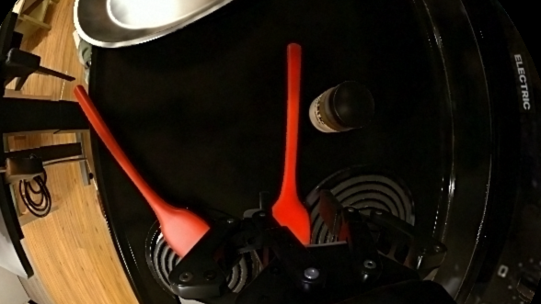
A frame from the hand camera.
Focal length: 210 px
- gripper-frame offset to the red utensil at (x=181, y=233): 0.12 m to the left, 0.07 m down and 0.05 m forward.
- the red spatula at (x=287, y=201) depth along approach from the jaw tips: 0.06 m.
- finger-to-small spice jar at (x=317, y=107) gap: 0.09 m.
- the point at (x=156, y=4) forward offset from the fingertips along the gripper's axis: 0.10 m.
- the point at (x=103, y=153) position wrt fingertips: 0.25 m to the left, 0.03 m up and 0.08 m forward.
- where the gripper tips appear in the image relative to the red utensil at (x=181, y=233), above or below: Above.
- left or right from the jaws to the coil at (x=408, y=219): Right.
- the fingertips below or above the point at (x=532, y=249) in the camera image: Above.
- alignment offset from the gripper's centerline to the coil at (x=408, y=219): 0.20 m to the right and 0.07 m down.
